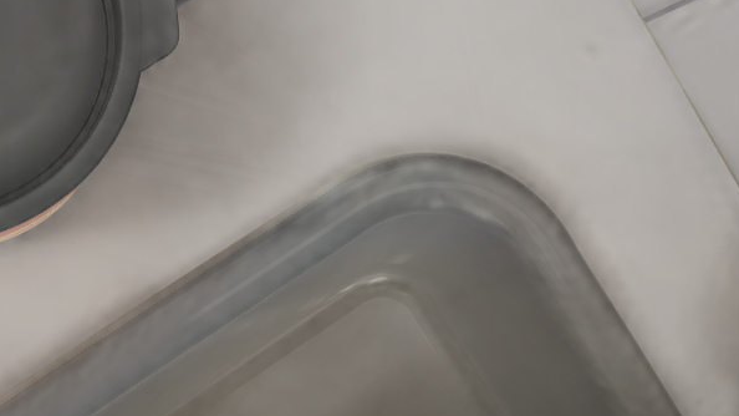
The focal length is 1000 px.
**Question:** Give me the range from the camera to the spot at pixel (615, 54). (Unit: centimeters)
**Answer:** 24.7

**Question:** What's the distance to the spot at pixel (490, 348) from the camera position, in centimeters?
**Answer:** 27.4

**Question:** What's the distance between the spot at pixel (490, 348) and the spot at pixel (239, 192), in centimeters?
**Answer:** 9.5

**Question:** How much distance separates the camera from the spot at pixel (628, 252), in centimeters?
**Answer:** 24.4

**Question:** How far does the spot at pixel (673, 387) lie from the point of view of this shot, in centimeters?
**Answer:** 24.5

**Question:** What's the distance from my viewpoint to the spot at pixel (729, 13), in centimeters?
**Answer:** 22.6

